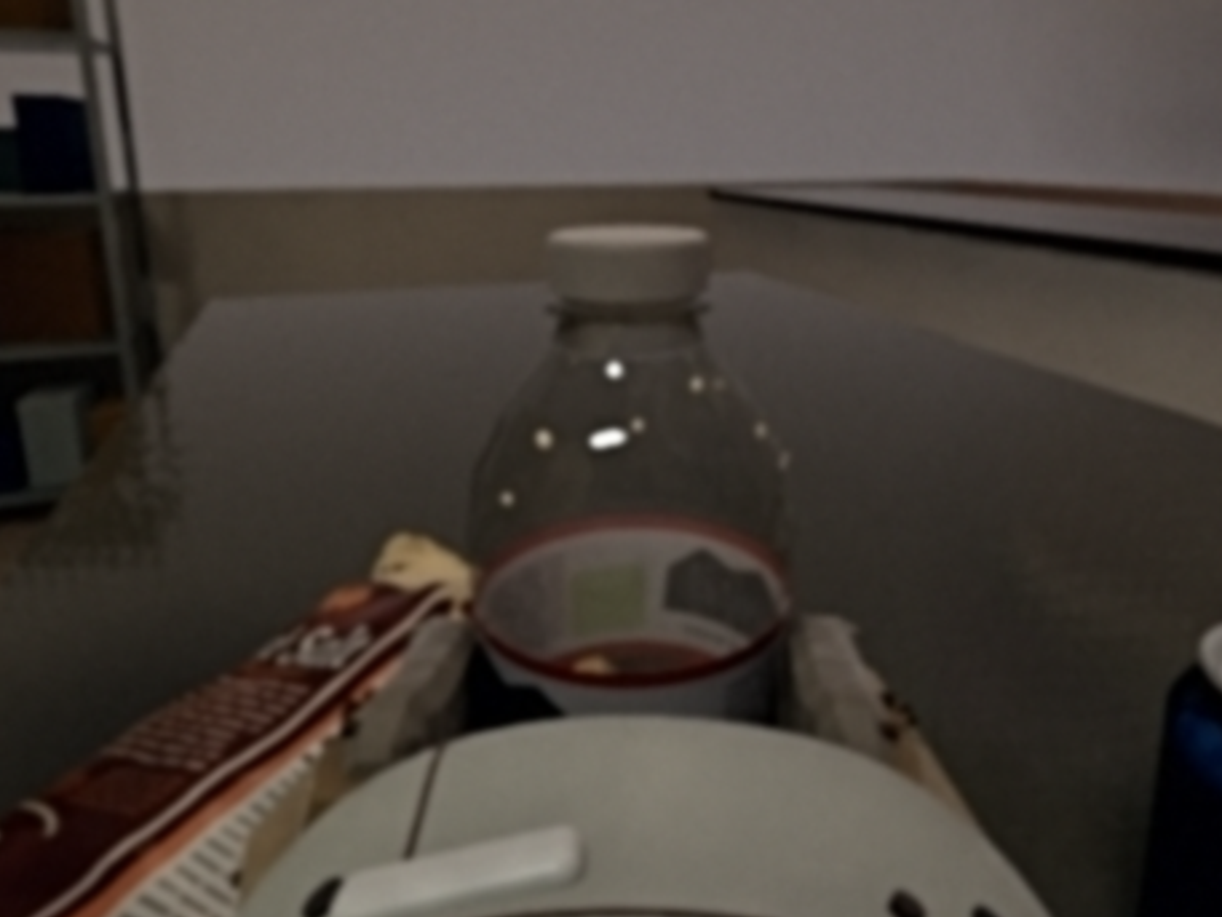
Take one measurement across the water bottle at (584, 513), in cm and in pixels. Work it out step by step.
Actual span ≈ 5.8 cm
Endpoints: (467, 513), (793, 513)
Span in the image = 793 - 467 = 326 px
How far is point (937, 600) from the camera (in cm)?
49.4
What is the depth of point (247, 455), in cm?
71.8
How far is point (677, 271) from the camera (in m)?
0.147
